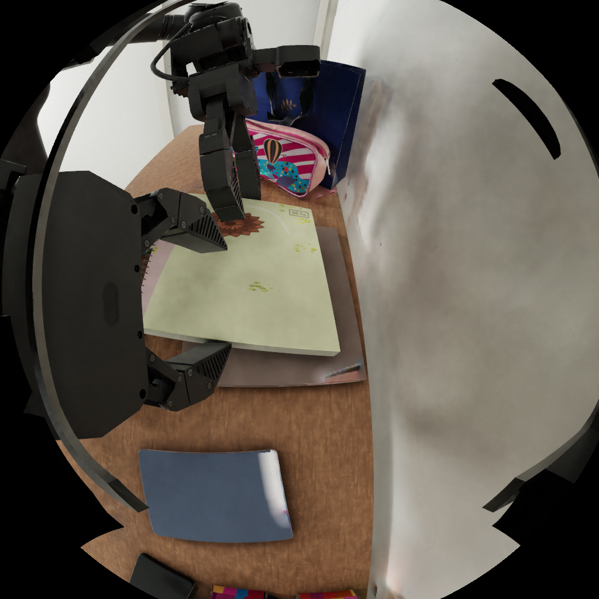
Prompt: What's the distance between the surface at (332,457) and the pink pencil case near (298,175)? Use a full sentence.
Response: As the crow flies, the surface at (332,457) to the pink pencil case near (298,175) is 0.409 m.

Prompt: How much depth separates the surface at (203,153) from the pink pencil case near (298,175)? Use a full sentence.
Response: Relative to the surface at (203,153), the pink pencil case near (298,175) is further back by 0.188 m.

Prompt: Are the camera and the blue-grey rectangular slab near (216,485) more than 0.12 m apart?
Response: yep

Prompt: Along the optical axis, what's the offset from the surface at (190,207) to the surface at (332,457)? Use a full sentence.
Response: Along the optical axis, the surface at (332,457) is offset behind the surface at (190,207) by 0.067 m.

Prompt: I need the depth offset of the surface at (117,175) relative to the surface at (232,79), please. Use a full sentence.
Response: The front-to-back separation from the surface at (232,79) back to the surface at (117,175) is 1.044 m.

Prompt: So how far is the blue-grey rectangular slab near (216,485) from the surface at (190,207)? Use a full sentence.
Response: The segment joining the blue-grey rectangular slab near (216,485) and the surface at (190,207) has a length of 0.240 m.

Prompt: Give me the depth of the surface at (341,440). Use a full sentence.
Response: The image puts the surface at (341,440) at a depth of 0.206 m.

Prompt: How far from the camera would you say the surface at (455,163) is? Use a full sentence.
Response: The depth of the surface at (455,163) is 0.137 m.

